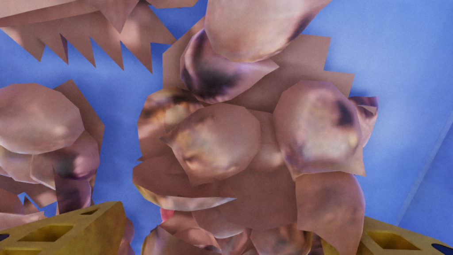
<question>Q: Based on the wrist camera image, which vertical direction must the end effector shift to point directly at point (323, 12)?</question>
<answer>Up</answer>
<question>Is point (431, 74) found on the right side of the jaws from the camera's view?</question>
<answer>Yes</answer>
<question>Say how far the tool tip is from point (375, 31).</question>
<answer>3.7 in</answer>
<question>Where does point (323, 12) sit, left or right, with respect to the gripper?</question>
<answer>Right</answer>
<question>How much higher or lower than the tool line is point (431, 74), as seen by the wrist camera?</question>
<answer>Up 2.2 in</answer>
